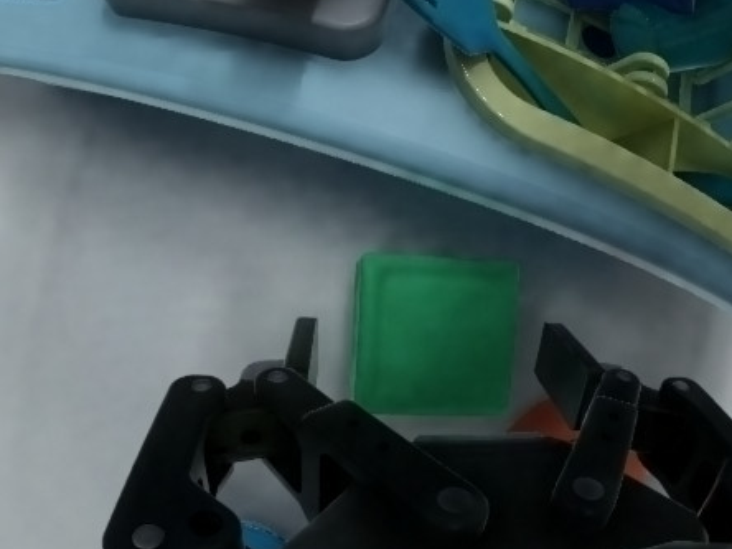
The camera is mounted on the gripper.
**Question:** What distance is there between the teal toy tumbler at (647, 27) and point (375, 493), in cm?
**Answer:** 18.1 cm

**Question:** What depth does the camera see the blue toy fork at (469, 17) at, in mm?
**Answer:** 97 mm

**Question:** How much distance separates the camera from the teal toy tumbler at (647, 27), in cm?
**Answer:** 14.1 cm

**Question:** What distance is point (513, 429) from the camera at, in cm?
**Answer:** 20.6 cm

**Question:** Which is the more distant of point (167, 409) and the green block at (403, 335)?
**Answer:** The green block at (403, 335)

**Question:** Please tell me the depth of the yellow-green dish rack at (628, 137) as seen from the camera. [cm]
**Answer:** 13.7 cm

